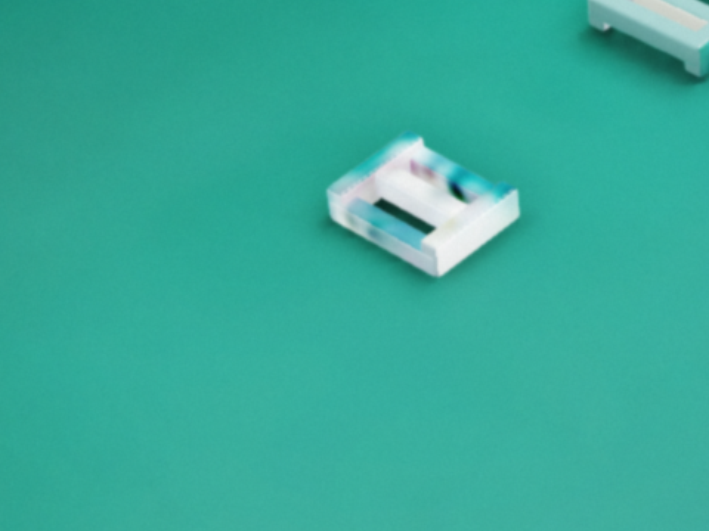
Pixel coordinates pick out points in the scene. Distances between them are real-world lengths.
the spot at pixel (213,117)–the spot at pixel (427,155) distance - 3.3 centimetres
depth to the spot at pixel (192,487) - 53.1 centimetres
the spot at pixel (427,155) depth from viewpoint - 57.0 centimetres
the spot at pixel (213,117) distance from viewpoint - 58.6 centimetres
